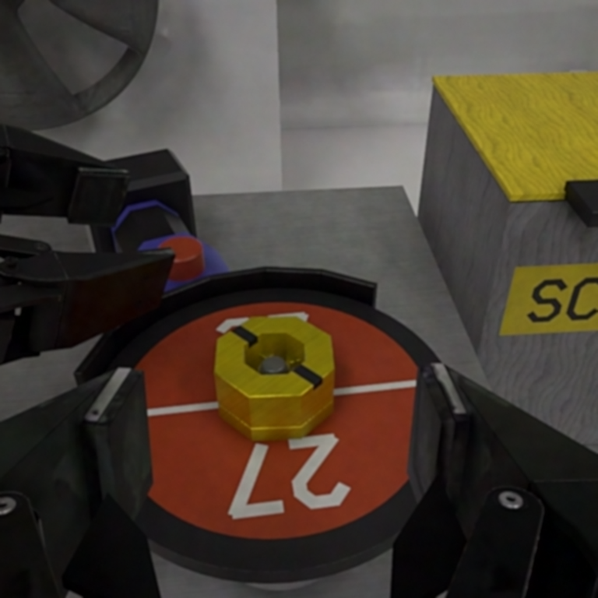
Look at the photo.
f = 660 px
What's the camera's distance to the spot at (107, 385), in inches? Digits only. 5
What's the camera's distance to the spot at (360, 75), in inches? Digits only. 42
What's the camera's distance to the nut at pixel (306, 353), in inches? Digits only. 9
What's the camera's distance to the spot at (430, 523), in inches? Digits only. 4
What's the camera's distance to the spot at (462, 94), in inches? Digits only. 19
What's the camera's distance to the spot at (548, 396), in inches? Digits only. 19
